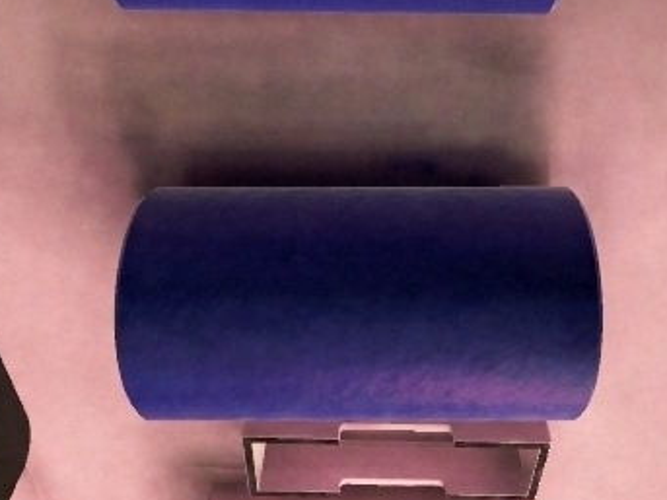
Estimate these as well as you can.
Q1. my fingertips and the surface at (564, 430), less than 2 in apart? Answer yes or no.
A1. No.

